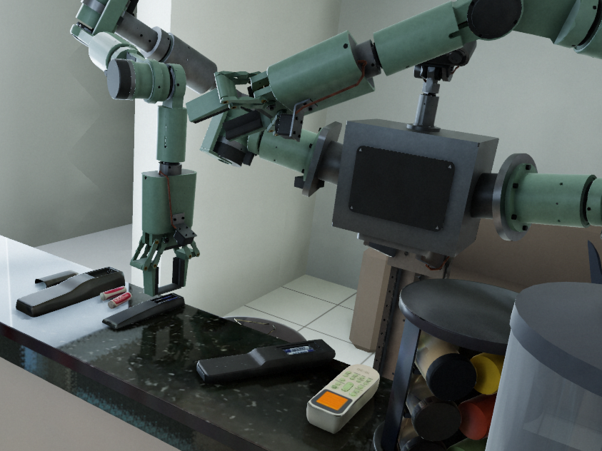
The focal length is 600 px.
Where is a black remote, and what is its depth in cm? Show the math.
Pixel: (321, 355)
Opposite edges: (197, 371), (333, 349)
Span in pixels = sqrt((333 - 197)^2 + (371 - 349)^2) = 138 px
Physical span ≈ 21.1 cm
Distance from the camera = focal length * physical span / span in pixels = 600 * 21.1 / 138 = 91.7 cm
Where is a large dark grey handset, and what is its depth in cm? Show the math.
Pixel: (115, 278)
Opposite edges: (17, 310), (123, 272)
Span in pixels = sqrt((123 - 17)^2 + (310 - 272)^2) = 113 px
Physical span ≈ 19.8 cm
Distance from the camera = focal length * physical span / span in pixels = 600 * 19.8 / 113 = 105.1 cm
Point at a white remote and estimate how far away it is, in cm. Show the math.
Pixel: (340, 410)
Opposite edges: (329, 382), (357, 411)
Span in pixels = sqrt((357 - 329)^2 + (411 - 382)^2) = 40 px
Physical span ≈ 5.2 cm
Distance from the camera = focal length * physical span / span in pixels = 600 * 5.2 / 40 = 78.0 cm
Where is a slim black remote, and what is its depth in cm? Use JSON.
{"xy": [154, 309], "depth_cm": 99.5}
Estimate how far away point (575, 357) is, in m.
0.32
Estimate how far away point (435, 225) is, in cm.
116.6
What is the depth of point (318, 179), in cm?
133.9
